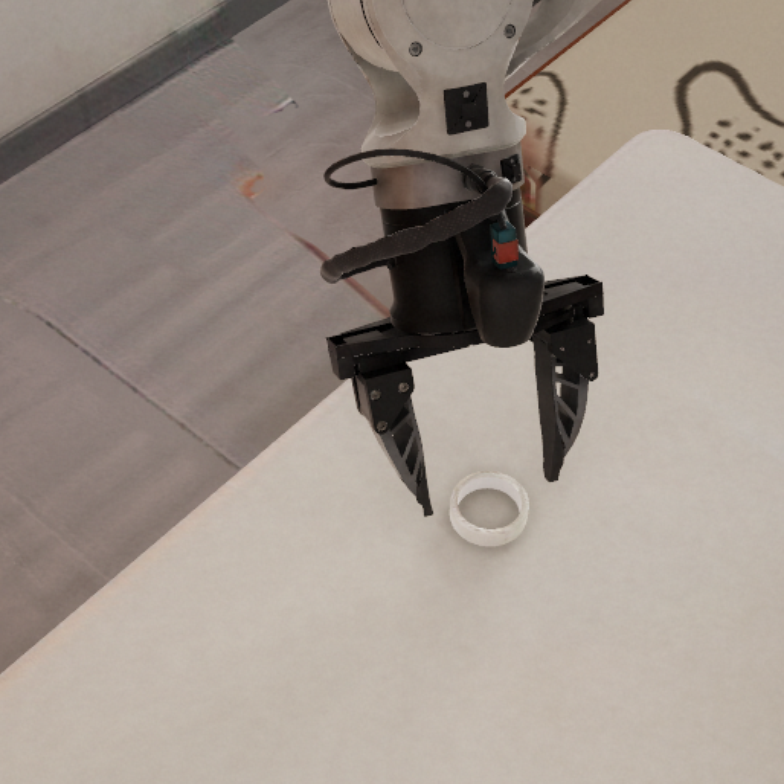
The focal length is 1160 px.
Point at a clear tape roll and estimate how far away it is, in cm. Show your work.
Position in the image: (467, 484)
Opposite edges: (450, 508), (529, 508)
Apparent span = 529 - 450 = 79 px
Physical span ≈ 4.5 cm
Distance from the camera = focal length · physical span / apparent span = 1160 · 4.5 / 79 = 66.1 cm
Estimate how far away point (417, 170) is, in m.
0.540
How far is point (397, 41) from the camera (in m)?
0.496
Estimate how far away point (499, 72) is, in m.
0.518
